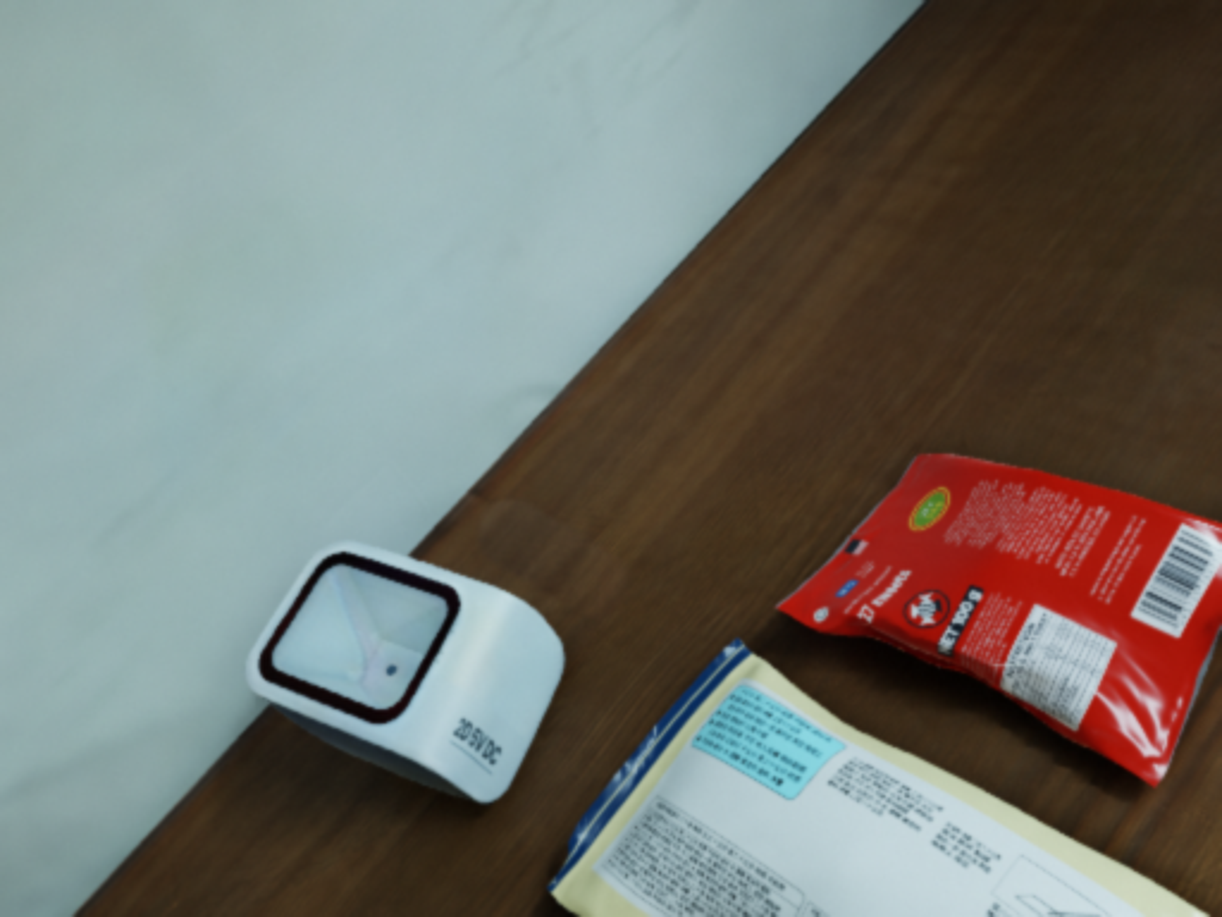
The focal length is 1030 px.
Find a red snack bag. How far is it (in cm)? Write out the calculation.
Position in the image: (1089, 619)
Edge pixels: (873, 509), (1207, 664)
Apparent size = sqrt((1207 - 873)^2 + (664 - 509)^2) = 368 px
Physical size ≈ 15.0 cm
Depth = focal length * physical size / apparent size = 1030 * 15.0 / 368 = 42.0 cm
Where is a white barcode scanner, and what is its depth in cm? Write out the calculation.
Position in the image: (366, 650)
Edge pixels: (276, 609), (541, 720)
Apparent size = sqrt((541 - 276)^2 + (720 - 609)^2) = 287 px
Physical size ≈ 13.9 cm
Depth = focal length * physical size / apparent size = 1030 * 13.9 / 287 = 49.9 cm
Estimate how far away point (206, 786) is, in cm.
58.2
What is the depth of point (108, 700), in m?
0.541
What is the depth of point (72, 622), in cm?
51.8
